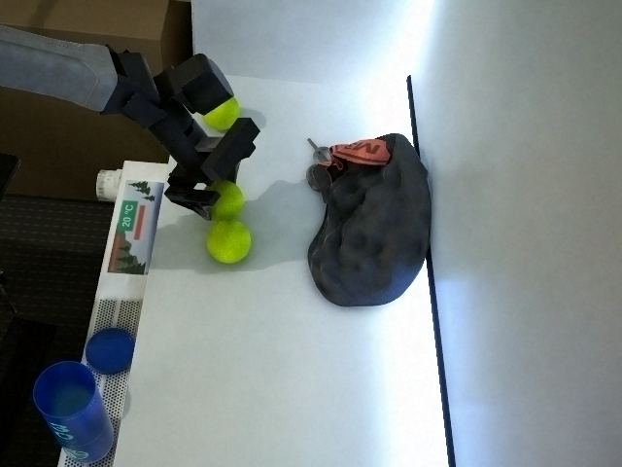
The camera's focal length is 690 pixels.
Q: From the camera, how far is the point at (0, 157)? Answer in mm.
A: approximately 1154 millimeters
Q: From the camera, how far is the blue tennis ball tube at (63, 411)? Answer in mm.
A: approximately 984 millimeters
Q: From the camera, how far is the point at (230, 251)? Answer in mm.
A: approximately 995 millimeters
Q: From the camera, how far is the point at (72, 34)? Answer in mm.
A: approximately 1500 millimeters
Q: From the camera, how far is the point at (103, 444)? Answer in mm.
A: approximately 977 millimeters
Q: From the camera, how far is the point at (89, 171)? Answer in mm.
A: approximately 1880 millimeters
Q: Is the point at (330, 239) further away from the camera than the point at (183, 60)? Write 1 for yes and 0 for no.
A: 0
